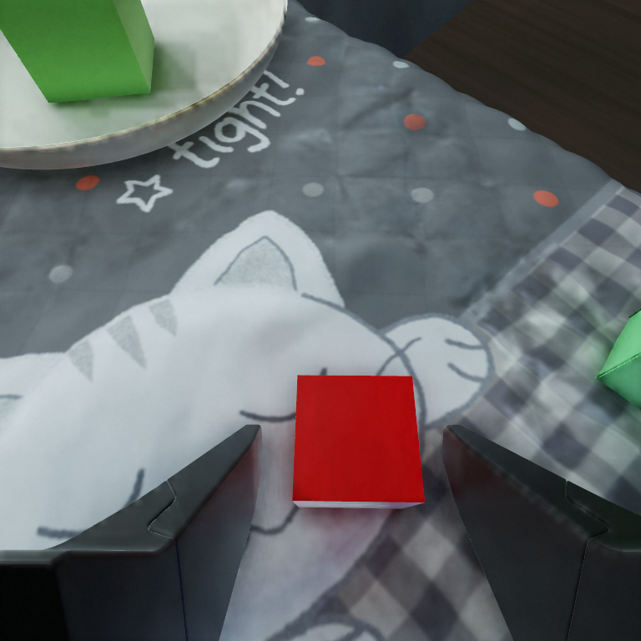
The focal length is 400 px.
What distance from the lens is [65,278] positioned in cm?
15.2

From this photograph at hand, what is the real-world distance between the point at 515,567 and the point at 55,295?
163mm

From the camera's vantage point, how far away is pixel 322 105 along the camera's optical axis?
196 millimetres

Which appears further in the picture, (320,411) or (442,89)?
(442,89)

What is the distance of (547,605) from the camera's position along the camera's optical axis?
66mm

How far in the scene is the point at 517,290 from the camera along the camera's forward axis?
0.478 ft

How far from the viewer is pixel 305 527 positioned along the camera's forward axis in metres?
0.110

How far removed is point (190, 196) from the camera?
0.169 m

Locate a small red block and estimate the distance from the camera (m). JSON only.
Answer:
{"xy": [381, 470], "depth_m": 0.091}

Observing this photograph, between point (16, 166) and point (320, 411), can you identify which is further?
point (16, 166)

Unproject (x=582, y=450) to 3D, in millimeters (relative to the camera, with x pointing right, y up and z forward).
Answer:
(79, -39, 120)

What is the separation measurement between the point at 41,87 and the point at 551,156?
0.238 metres

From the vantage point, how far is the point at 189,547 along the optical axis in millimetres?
62

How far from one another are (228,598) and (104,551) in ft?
0.162

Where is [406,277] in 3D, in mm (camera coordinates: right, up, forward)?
(32, 16, 149)

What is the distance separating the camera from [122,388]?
0.411 feet

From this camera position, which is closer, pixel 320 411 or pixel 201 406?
pixel 320 411
